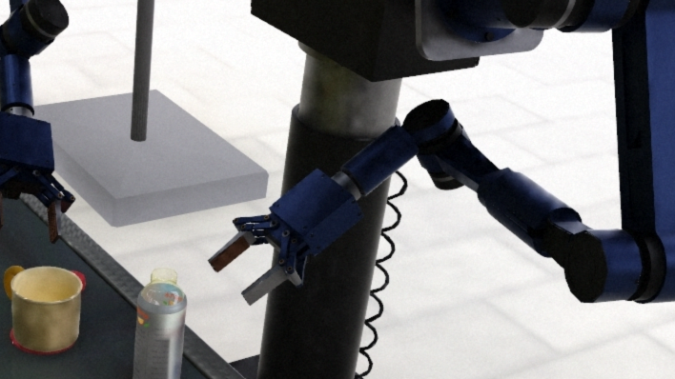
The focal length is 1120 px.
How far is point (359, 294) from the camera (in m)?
1.70
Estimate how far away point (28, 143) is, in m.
1.52
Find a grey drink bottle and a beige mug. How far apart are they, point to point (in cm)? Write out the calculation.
Grey drink bottle: pixel (153, 328), depth ≈ 132.3 cm
Beige mug: pixel (35, 306), depth ≈ 141.5 cm
Offset in the image plane ≈ 15.6 cm
Depth offset = 141.5 - 132.3 = 9.2 cm
Total distance = sqrt(offset in the image plane^2 + depth offset^2) = sqrt(15.6^2 + 9.2^2) = 18.1 cm
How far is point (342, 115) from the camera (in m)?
1.54
